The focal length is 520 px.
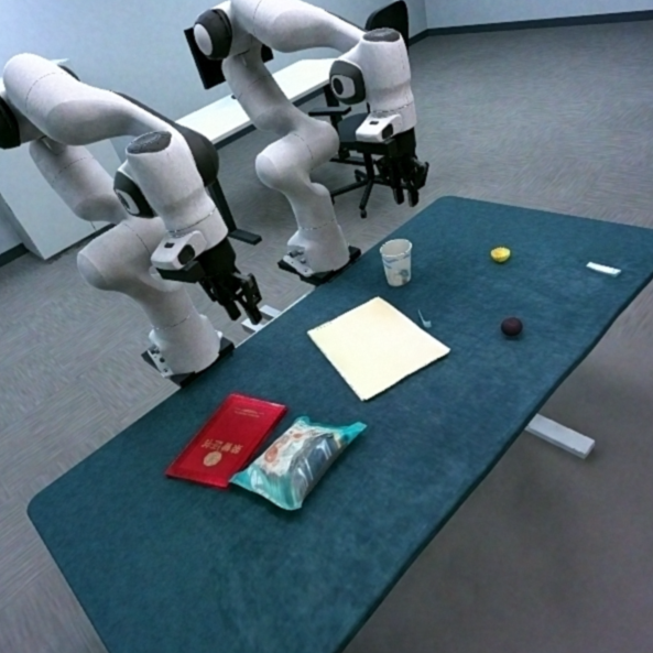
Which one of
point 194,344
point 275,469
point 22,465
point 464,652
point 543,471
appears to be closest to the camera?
point 275,469

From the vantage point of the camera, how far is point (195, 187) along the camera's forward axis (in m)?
0.779

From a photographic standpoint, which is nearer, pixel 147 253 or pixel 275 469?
pixel 275 469

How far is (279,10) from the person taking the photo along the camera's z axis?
108.5 centimetres

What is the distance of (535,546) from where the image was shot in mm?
1517

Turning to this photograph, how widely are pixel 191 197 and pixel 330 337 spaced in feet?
1.968

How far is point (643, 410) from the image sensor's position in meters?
1.785

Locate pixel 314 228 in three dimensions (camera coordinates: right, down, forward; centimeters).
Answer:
(-3.4, -27.3, 144.4)

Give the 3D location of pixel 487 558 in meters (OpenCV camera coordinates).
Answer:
(0.476, 0.689, 1.523)

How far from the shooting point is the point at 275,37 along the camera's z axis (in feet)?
3.654

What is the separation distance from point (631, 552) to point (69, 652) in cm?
171.0

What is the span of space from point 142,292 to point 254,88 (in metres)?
0.587

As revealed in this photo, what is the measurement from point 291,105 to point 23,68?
24.59 inches

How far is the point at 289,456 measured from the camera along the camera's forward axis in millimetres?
975

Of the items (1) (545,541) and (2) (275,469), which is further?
(1) (545,541)

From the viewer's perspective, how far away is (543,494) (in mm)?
1634

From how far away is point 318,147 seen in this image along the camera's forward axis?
1337mm
